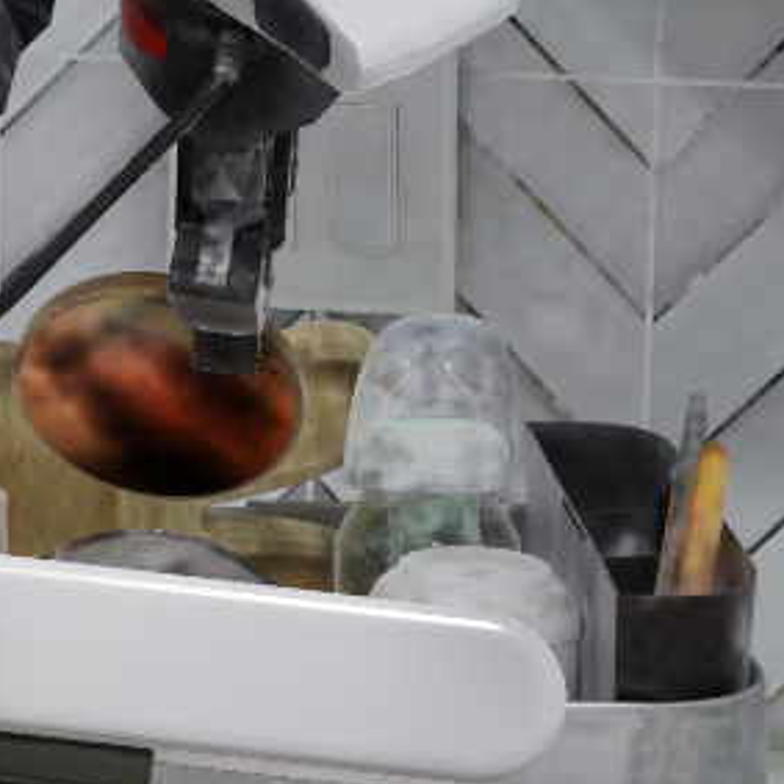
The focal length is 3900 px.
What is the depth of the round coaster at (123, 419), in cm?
130.0
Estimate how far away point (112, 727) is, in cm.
64.1
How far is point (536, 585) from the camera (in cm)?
139.3
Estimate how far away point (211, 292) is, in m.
1.163
